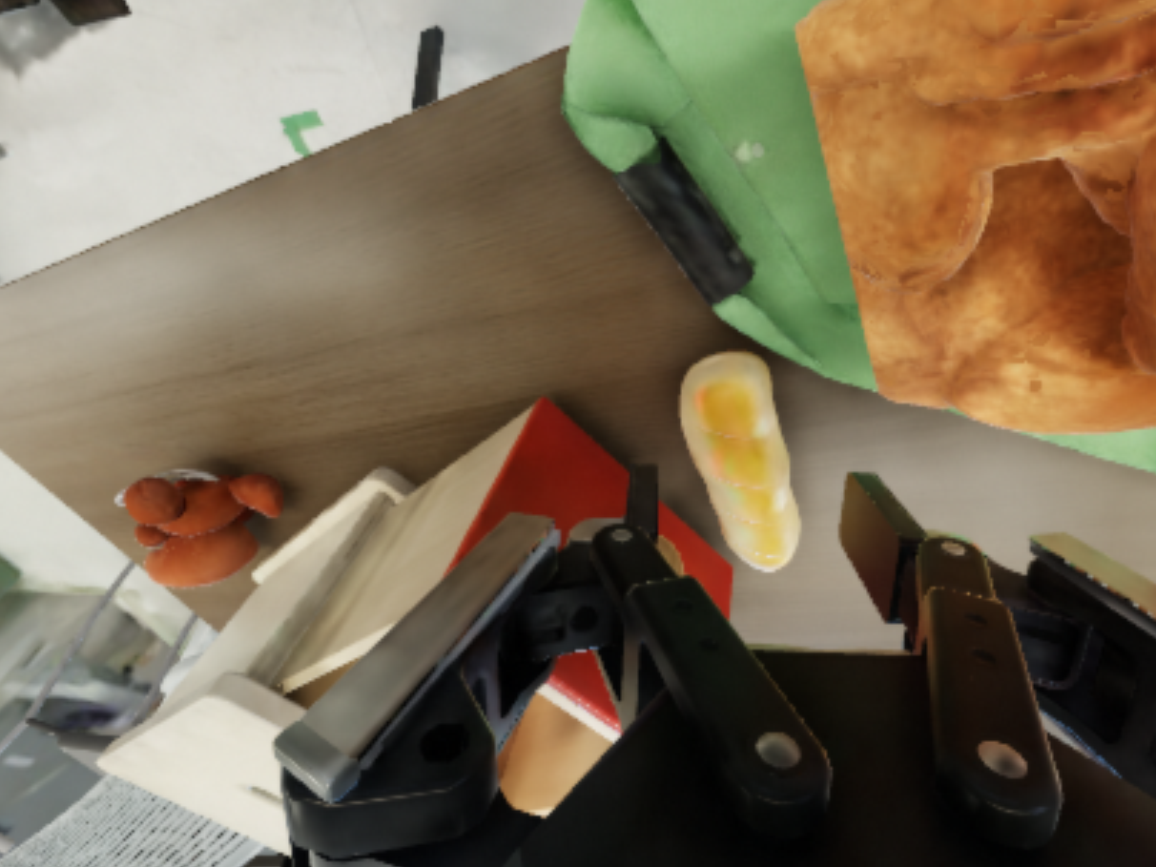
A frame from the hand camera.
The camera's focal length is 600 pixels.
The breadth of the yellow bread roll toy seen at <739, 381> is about 3.1 centimeters.
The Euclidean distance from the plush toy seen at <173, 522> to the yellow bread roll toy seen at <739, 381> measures 27.5 centimeters.
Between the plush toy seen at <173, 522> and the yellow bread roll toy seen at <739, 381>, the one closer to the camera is the yellow bread roll toy.
